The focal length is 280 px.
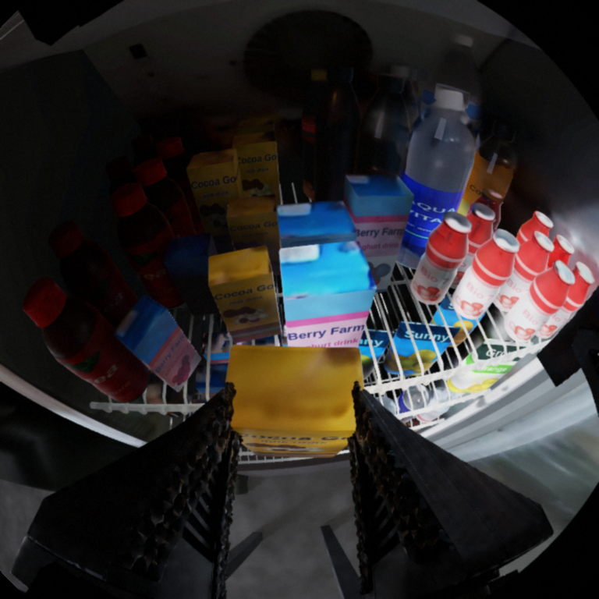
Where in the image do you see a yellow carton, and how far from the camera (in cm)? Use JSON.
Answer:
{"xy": [256, 301], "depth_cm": 21.1}

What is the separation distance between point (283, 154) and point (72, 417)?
441mm

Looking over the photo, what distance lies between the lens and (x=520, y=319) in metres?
0.221

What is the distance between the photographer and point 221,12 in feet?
0.533

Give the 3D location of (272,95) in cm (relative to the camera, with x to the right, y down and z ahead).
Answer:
(-3.7, -28.2, 31.2)

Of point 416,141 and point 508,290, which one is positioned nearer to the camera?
point 416,141

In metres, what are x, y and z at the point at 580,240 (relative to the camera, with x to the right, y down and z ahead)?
(0.302, -0.063, 0.185)

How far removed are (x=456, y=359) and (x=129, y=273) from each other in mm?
571

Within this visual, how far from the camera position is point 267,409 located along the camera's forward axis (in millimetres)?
83

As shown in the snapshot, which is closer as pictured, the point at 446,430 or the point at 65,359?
the point at 65,359

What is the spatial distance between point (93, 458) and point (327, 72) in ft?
1.787

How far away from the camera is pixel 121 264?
293 mm

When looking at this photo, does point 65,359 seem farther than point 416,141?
No

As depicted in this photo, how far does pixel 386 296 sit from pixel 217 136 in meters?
0.559

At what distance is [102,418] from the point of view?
0.713 ft

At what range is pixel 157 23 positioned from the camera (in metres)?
0.153

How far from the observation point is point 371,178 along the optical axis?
0.206 metres

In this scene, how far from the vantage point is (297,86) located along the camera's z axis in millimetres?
298
